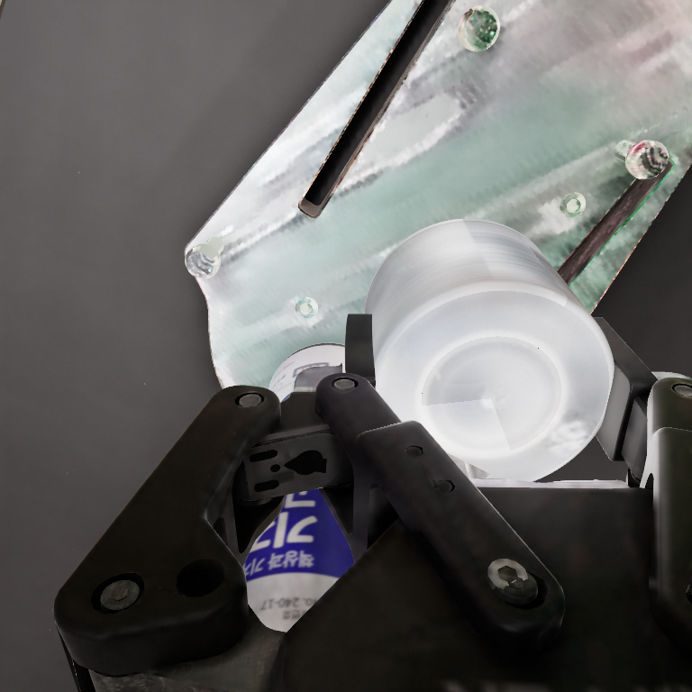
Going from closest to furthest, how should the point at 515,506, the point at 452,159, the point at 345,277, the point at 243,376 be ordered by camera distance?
1. the point at 515,506
2. the point at 452,159
3. the point at 345,277
4. the point at 243,376

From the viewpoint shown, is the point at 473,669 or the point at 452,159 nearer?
the point at 473,669

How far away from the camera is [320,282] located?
275 millimetres

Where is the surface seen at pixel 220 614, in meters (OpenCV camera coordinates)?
(-0.016, 0.033, 0.075)

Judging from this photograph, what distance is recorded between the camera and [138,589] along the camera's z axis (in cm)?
7.7

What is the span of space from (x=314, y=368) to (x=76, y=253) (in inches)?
8.01

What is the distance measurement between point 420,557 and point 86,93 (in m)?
0.26

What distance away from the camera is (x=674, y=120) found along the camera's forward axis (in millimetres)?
240

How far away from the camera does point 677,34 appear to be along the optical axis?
226 mm

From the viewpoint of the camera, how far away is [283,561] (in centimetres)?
16.7

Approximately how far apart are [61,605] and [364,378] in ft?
0.23

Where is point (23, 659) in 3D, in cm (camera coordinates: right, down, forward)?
(-23.3, 22.6, 43.5)

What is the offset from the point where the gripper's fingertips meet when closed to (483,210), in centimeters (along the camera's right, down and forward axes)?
(2.4, -5.6, 8.6)

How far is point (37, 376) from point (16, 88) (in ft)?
0.48

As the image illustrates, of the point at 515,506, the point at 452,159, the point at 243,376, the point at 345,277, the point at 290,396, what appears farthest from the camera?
the point at 243,376

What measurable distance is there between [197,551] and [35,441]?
12.17 inches

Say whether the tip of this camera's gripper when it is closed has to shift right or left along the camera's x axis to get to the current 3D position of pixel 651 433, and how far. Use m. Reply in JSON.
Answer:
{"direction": "right", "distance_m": 0.021}

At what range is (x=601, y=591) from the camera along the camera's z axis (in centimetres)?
8.0

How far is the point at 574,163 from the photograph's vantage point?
248mm

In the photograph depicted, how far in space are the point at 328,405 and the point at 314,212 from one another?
0.545 feet

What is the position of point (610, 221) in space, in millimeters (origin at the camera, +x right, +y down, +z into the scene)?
(118, -56, 270)

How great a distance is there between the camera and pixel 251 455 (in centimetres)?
11.6

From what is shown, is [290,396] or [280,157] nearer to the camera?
[290,396]

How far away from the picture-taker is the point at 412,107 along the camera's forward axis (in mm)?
240

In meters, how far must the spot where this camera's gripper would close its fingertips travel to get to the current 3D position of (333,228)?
0.11

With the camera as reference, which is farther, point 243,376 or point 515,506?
point 243,376

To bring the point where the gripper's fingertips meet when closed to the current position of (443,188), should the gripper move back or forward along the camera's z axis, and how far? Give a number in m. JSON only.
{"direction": "forward", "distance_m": 0.083}
